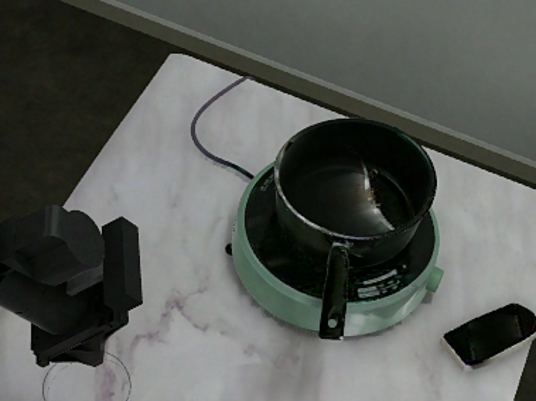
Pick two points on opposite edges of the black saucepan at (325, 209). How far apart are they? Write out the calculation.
True size ≈ 18.6 cm
Edges: (273, 174), (394, 256)
Size in the image = sqrt((394 - 273)^2 + (256 - 174)^2) = 146 px
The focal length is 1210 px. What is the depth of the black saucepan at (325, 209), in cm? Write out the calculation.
Depth = focal length * true size / size in the image = 1210 * 18.6 / 146 = 154.2 cm
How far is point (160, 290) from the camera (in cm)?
153.0
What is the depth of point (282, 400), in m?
1.46
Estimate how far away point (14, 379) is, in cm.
141.2
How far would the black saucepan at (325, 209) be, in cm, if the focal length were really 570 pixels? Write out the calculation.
Depth = focal length * true size / size in the image = 570 * 18.6 / 146 = 72.6 cm
